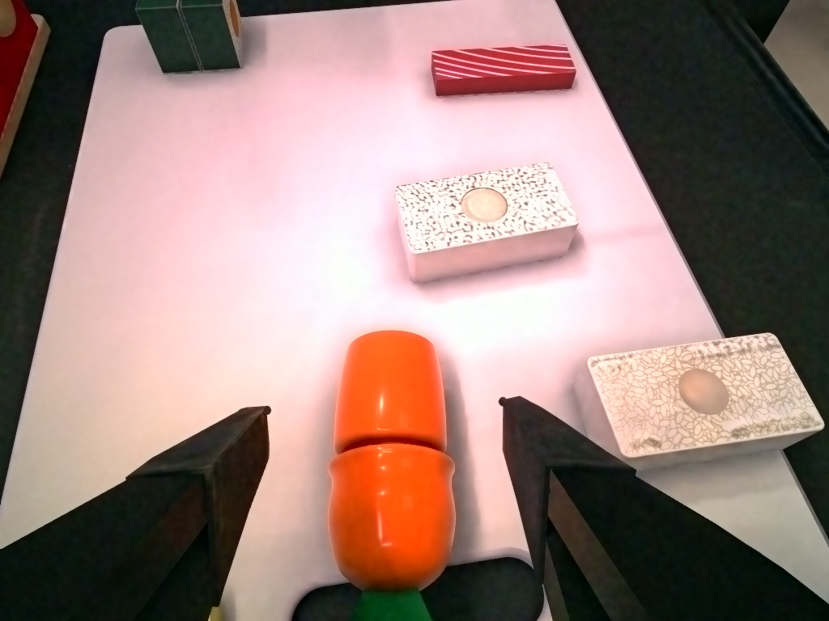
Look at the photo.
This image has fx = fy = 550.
Seen from the camera, which is farther off, the toy carrot near <408, 530> or the red block near <454, 81>?
A. the red block
B. the toy carrot
-> A
Give me a length estimate for the red block near <454, 81>.
A. 11 in
B. 6 in
C. 3 in
-> C
Which sits in front relative to the camera, the green sushi slice near <206, 31> or the white block near <647, 401>?
A. the green sushi slice
B. the white block
-> B
